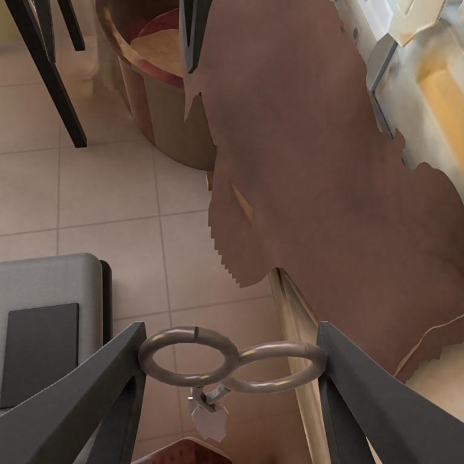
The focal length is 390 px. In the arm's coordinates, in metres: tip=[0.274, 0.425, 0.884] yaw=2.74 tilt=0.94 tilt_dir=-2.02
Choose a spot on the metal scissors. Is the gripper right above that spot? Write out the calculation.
Metal scissors: pixel (208, 414)
Where the gripper would land: (211, 413)
Error right in the picture: about -0.007 m
Error up in the picture: about -0.020 m
Picture right, in the arm's axes = (cos(yaw), sin(yaw)) = (cos(2.74), sin(2.74)) = (-0.920, 0.391)
Picture up, in the arm's axes = (-sin(yaw), cos(yaw)) = (-0.391, -0.920)
Move = error right * picture right + error up * picture up = -0.007 * (-0.920, 0.391) + (-0.020) * (-0.391, -0.920) = (0.014, 0.016) m
Target = tip + move = (0.274, 0.425) + (0.014, 0.016) = (0.288, 0.441) m
Distance to move = sqrt(0.014^2 + 0.016^2) = 0.021 m
Lined up (within 0.02 m)? 0.021 >= 0.02, so no
